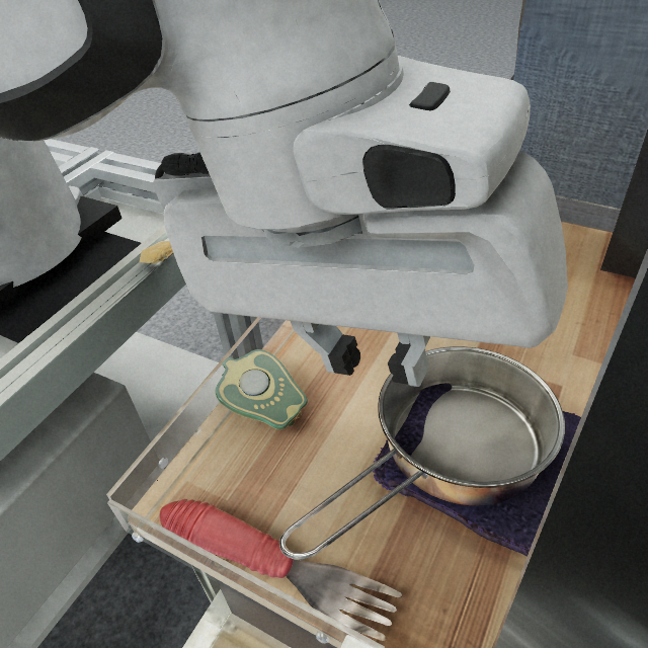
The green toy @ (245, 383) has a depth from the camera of 35.4 centimetres.
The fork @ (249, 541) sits 28.5 centimetres from the camera.
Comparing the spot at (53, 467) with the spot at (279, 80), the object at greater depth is the spot at (53, 467).
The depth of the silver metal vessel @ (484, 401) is 34.7 centimetres.
